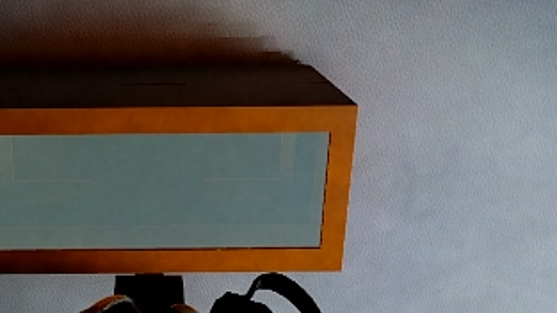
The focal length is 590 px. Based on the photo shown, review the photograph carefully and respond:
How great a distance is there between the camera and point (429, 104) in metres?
0.261

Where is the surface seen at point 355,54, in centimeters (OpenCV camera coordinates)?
(2.9, -4.2, 24.5)

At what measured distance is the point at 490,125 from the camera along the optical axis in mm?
271

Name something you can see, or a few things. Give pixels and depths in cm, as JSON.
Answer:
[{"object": "case", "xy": [246, 176], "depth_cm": 19.7}]

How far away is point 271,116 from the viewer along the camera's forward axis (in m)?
0.190

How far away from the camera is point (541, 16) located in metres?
0.257

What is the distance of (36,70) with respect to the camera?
212 millimetres

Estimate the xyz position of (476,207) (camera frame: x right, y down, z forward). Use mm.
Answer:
(81, 20, 285)

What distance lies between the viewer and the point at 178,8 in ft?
0.726

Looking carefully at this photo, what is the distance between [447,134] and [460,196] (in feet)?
0.099

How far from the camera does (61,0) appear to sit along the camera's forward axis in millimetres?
209

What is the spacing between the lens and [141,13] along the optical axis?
0.219 metres
